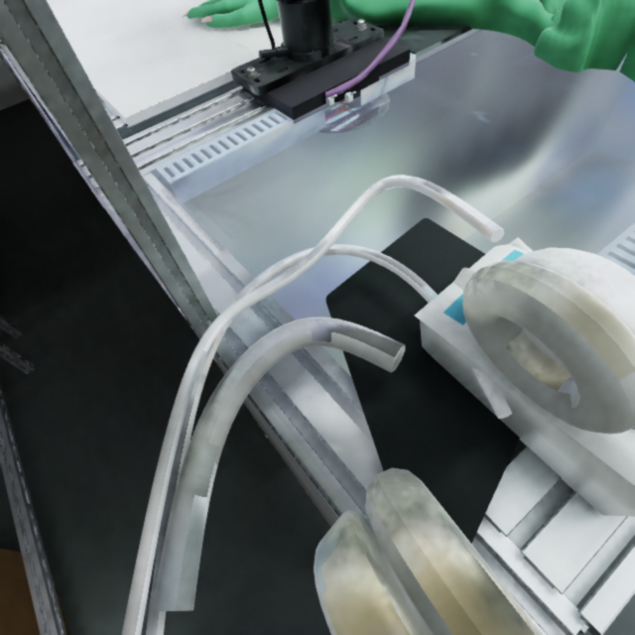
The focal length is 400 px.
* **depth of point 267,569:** 39.8 in
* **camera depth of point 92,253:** 70.9 in
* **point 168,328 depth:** 58.9 in
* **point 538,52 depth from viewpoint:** 18.5 in
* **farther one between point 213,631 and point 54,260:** point 54,260
